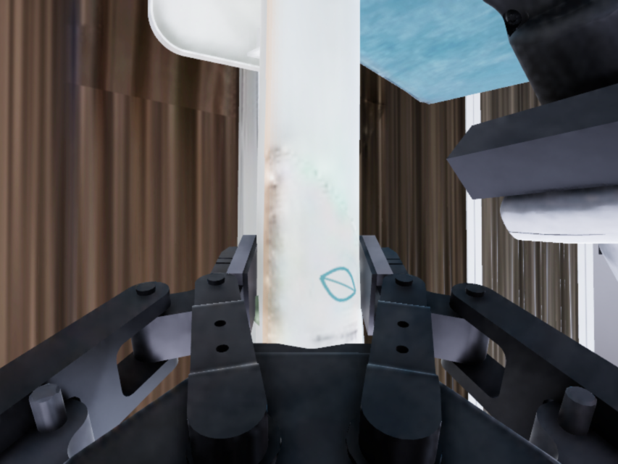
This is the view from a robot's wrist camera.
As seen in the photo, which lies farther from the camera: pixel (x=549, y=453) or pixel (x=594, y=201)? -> Pixel (x=594, y=201)
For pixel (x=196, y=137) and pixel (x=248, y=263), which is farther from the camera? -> Pixel (x=196, y=137)
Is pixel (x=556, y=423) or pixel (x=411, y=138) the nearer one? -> Pixel (x=556, y=423)
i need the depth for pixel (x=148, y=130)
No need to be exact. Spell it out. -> Sixty-nine centimetres
